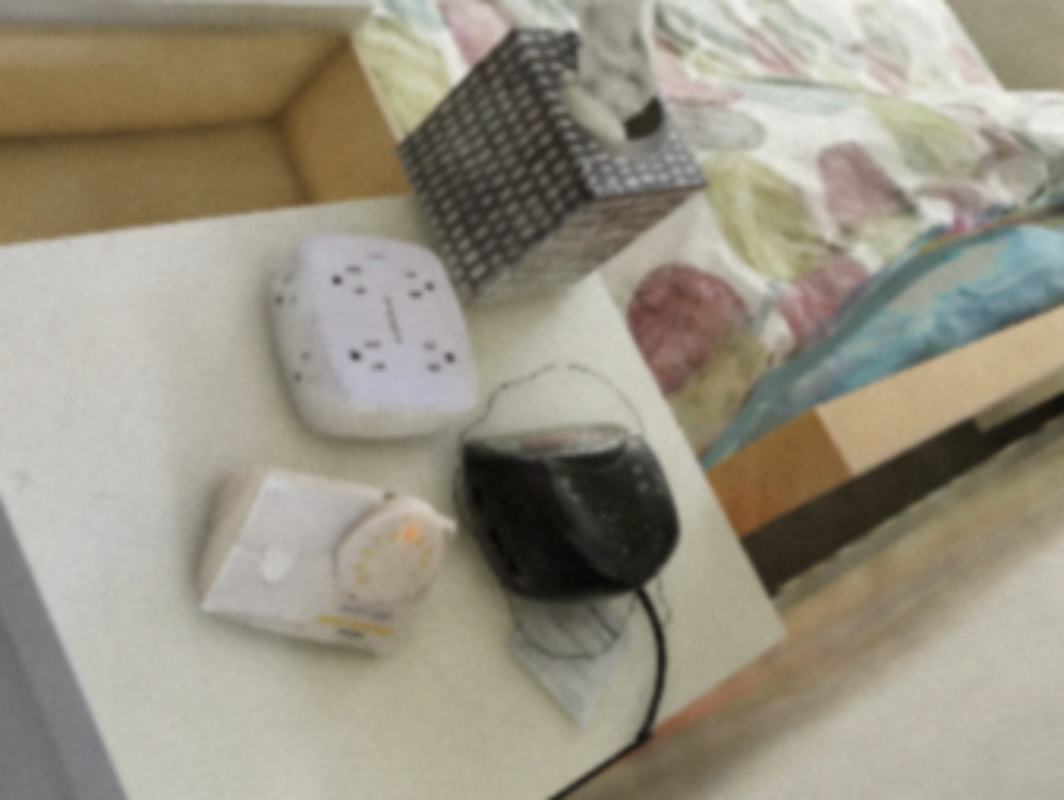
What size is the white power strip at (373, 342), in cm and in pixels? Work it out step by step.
Real size ≈ 11.3 cm
Edges: (347, 236), (397, 437)
Size in pixels = √((397 − 347)² + (437 − 236)²) = 207 px
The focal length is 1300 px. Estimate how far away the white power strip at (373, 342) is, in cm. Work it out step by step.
Distance = focal length × real size / size in pixels = 1300 × 11.3 / 207 = 71.0 cm
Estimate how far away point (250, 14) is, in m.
0.89
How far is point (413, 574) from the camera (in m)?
0.62
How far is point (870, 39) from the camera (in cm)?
200.9
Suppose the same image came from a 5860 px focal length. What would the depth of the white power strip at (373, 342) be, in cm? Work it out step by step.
Distance = focal length × real size / size in pixels = 5860 × 11.3 / 207 = 319.9 cm
